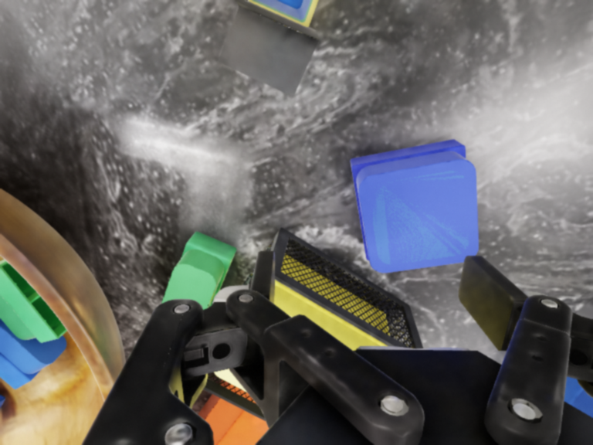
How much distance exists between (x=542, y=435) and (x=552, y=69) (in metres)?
0.206

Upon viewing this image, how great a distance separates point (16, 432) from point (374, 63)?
1.387 feet

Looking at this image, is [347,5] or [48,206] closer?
[347,5]

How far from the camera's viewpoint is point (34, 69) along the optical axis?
22.6 centimetres

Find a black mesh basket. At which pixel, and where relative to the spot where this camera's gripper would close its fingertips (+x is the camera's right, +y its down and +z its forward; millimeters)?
(297, 287), offset (-31, 17, 29)

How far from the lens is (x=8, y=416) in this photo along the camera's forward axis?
337mm

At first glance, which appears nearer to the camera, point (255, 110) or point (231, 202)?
point (255, 110)

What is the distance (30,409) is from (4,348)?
101 mm

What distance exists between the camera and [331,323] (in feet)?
0.737

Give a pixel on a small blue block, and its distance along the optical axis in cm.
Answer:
(426,213), 20.1 cm

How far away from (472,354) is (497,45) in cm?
17.8

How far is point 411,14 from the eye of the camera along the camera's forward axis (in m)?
0.198

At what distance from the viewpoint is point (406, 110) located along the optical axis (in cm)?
21.7

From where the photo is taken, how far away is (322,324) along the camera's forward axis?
0.218 meters

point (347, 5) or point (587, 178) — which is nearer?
point (347, 5)

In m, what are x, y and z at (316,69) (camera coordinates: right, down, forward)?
(0.012, -0.087, 0.213)

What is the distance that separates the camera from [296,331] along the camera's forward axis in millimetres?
93

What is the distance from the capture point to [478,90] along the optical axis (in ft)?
0.688

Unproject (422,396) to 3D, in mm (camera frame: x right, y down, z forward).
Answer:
(28, 38, 82)
